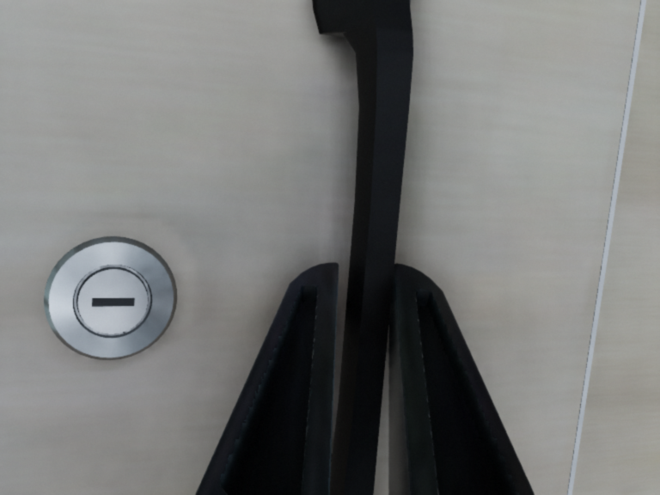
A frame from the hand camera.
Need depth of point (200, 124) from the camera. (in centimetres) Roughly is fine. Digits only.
12
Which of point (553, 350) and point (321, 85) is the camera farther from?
point (553, 350)
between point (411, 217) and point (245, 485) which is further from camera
point (411, 217)
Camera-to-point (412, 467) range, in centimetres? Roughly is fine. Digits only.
8
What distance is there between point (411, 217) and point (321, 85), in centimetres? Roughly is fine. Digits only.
3
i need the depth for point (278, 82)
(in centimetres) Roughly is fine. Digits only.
12
